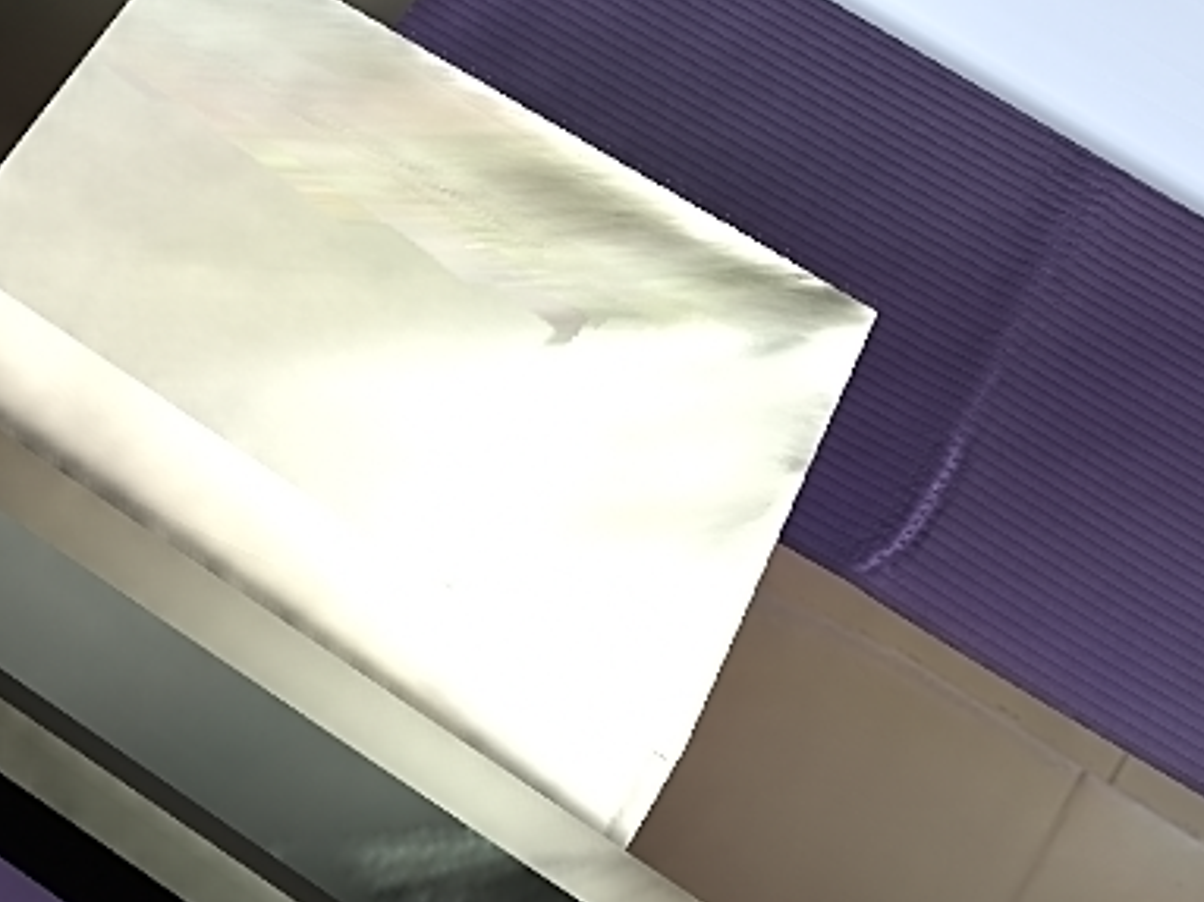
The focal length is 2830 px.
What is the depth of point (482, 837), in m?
1.31
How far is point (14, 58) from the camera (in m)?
1.78
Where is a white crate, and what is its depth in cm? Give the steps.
Position in the image: (271, 205)
Endpoints: (12, 152), (756, 584)
Span in pixels = √((756 − 12)² + (584 − 152)²) = 860 px
Actual span ≈ 39.9 cm
Depth = focal length × actual span ÷ span in pixels = 2830 × 39.9 ÷ 860 = 131.3 cm
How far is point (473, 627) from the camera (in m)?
1.28
